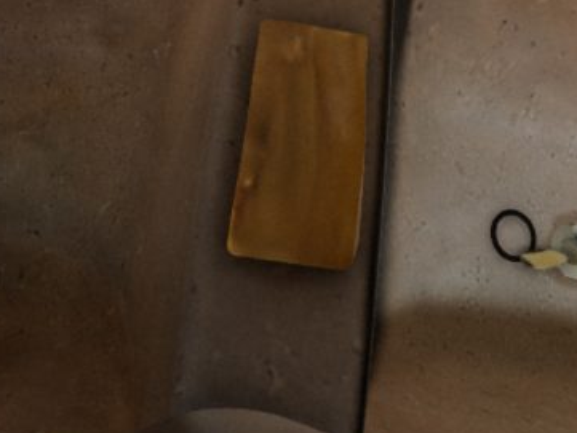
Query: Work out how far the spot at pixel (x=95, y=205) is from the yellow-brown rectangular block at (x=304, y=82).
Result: 0.291m.
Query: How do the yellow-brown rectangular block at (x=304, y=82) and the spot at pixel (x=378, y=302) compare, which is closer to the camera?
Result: The yellow-brown rectangular block at (x=304, y=82).
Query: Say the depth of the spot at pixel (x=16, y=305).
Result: 0.455m.
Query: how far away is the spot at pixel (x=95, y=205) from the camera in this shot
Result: 0.474m.
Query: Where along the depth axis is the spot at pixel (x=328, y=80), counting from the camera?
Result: 0.235m.
